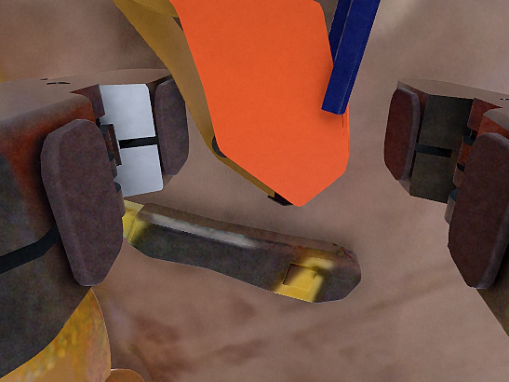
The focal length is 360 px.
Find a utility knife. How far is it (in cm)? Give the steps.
Position in the image: (268, 253)
Edges: (234, 278), (245, 225)
Apparent span = sqrt((245 - 234)**2 + (278 - 225)**2) = 54 px
Actual span ~ 3.0 cm
Distance = focal length * actual span / apparent span = 360 * 3.0 / 54 = 20.0 cm
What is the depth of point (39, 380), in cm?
16.2
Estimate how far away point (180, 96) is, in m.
0.13
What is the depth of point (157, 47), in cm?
11.4
